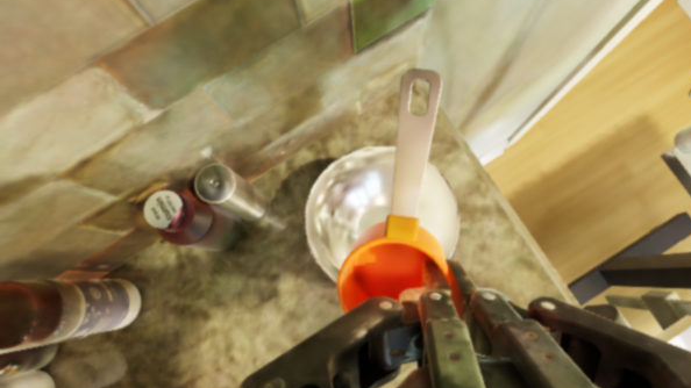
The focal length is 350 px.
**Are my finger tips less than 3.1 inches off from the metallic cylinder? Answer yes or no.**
No

